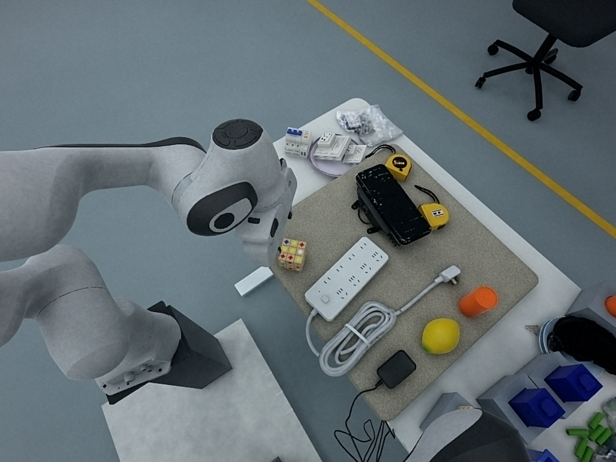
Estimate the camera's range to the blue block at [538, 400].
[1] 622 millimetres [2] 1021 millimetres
1
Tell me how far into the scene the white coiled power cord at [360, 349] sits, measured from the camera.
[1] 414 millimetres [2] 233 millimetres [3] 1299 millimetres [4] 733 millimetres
4
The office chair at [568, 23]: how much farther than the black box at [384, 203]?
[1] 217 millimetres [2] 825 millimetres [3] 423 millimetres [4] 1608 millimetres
2
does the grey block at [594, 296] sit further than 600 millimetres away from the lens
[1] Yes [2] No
1
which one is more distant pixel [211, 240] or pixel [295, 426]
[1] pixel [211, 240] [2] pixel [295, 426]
1
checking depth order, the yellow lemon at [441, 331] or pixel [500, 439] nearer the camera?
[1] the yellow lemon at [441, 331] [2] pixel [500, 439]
2
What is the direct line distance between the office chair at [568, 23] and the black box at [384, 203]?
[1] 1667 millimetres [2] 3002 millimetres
1
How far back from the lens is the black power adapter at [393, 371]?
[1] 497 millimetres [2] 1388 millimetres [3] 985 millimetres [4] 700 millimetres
4
